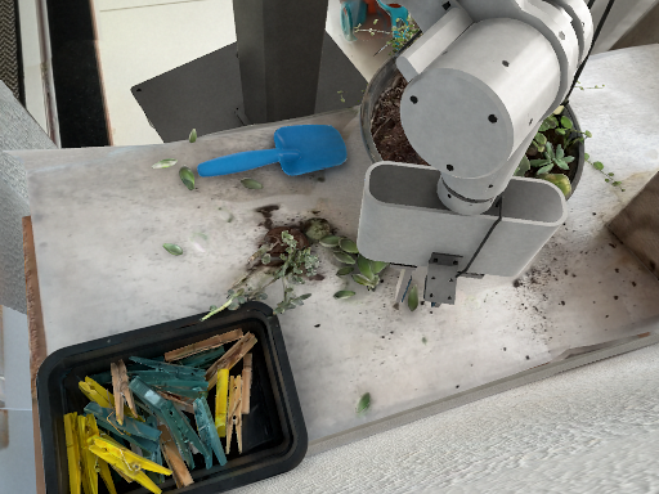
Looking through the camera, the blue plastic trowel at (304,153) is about 0.621 meters away.
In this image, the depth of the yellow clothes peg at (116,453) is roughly 0.433 meters.
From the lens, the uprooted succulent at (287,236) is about 0.489 meters away.
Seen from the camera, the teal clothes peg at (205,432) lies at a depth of 0.469 meters.
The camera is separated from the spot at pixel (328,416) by 0.513 meters.
